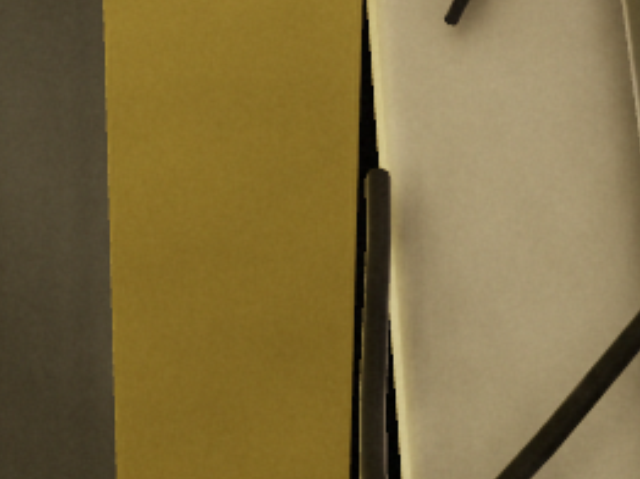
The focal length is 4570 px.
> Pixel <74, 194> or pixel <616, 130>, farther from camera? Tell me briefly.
Looks like pixel <74, 194>.
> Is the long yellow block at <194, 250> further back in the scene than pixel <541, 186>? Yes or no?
Yes
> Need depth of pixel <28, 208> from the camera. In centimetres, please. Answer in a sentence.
The camera is 192.5 centimeters from pixel <28, 208>.
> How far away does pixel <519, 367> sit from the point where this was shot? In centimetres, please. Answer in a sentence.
I'd say 87.6 centimeters.
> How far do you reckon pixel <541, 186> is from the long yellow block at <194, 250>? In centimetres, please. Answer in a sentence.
I get 18.5 centimeters.
